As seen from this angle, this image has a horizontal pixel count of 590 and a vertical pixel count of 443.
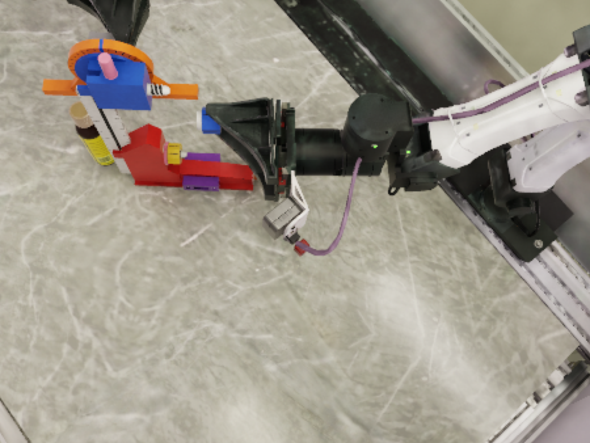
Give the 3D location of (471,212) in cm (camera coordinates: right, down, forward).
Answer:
(28.9, -1.4, 98.2)

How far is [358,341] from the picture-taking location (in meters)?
0.910

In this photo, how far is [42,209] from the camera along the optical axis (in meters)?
0.945

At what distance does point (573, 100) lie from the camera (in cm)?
57.9

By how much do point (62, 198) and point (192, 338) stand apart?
29.8 cm

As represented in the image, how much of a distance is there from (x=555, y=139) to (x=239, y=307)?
1.636ft

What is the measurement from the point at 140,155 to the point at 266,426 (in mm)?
423

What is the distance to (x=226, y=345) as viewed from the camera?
2.945ft

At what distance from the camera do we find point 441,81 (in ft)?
3.440

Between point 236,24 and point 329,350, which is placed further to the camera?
point 236,24

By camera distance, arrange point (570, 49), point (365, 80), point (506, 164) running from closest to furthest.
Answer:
point (570, 49), point (506, 164), point (365, 80)

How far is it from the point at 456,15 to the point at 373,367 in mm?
654

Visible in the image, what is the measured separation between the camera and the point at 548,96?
59.8 cm

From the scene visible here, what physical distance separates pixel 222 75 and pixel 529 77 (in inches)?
22.06

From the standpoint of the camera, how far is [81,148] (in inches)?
38.49

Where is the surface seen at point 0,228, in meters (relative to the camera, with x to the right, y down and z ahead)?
(-0.441, 0.011, 0.932)

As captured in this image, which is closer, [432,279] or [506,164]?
[506,164]

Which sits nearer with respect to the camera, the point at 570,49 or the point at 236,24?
the point at 570,49

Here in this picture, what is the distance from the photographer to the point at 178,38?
1.048 m

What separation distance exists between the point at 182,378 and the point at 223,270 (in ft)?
0.545

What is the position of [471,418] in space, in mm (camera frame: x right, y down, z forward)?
(259, 290, 884)

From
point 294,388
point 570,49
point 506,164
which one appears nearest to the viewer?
point 570,49

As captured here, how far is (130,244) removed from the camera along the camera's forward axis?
935 mm
